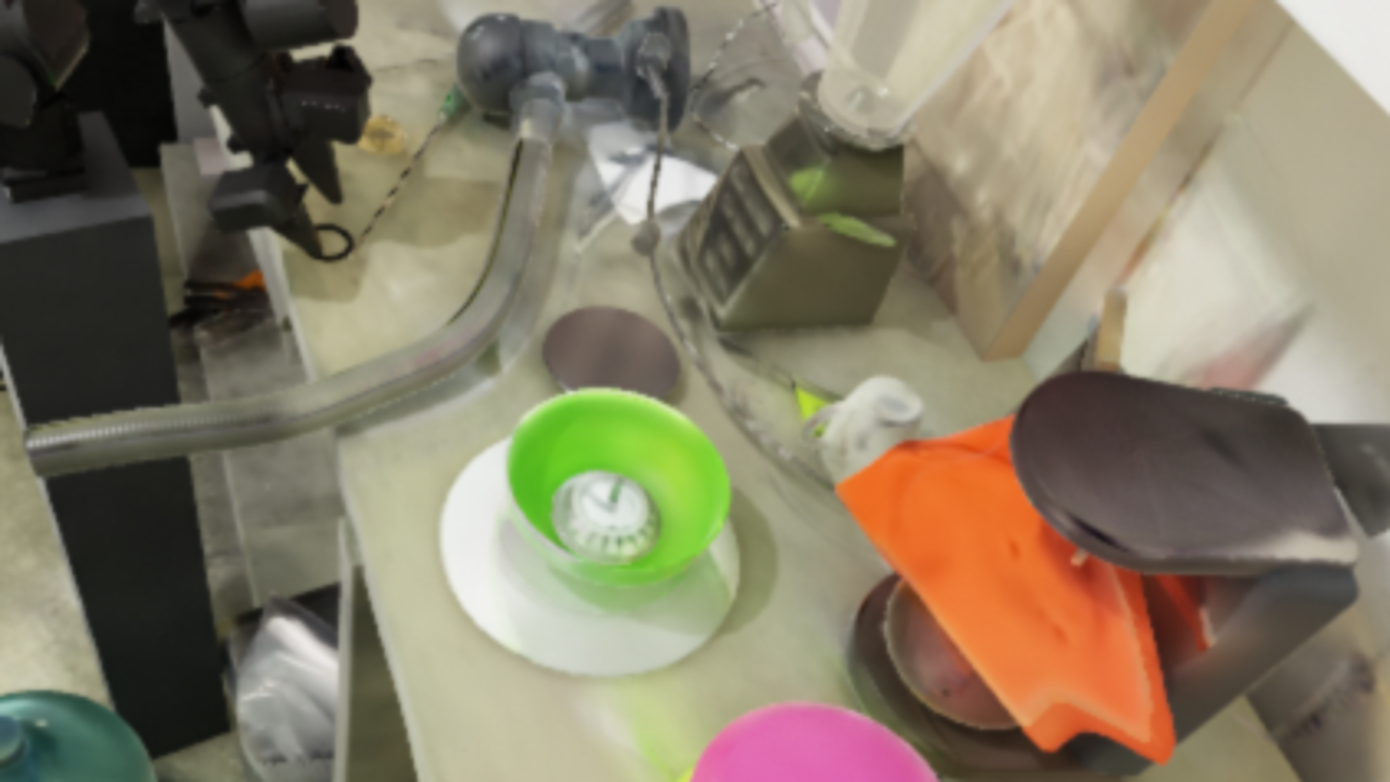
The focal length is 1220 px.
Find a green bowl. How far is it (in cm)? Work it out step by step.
Position in the image: (530, 461)
Edges: (506, 487), (728, 487)
Apparent size = 728 − 506 = 222 px
True size ≈ 15.7 cm
Depth = focal length × true size ÷ apparent size = 1220 × 15.7 ÷ 222 = 86.3 cm
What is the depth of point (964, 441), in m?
0.844
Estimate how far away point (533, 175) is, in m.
1.046
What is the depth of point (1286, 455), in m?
0.712
